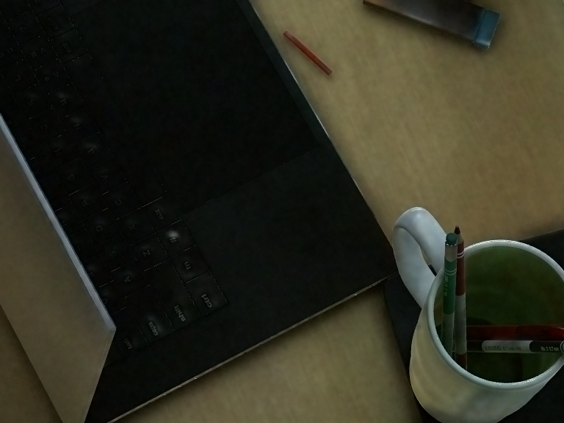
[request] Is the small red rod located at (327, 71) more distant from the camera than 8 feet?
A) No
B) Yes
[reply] A
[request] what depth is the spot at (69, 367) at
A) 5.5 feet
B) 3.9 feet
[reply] B
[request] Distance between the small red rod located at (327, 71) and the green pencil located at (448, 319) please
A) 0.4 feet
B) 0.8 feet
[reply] B
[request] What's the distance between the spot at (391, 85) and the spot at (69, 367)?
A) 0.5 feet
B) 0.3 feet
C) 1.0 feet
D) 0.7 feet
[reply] C
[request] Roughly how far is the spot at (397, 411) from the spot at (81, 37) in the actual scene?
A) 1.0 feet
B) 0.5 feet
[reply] A
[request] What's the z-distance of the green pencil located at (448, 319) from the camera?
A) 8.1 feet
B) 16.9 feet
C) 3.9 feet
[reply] C
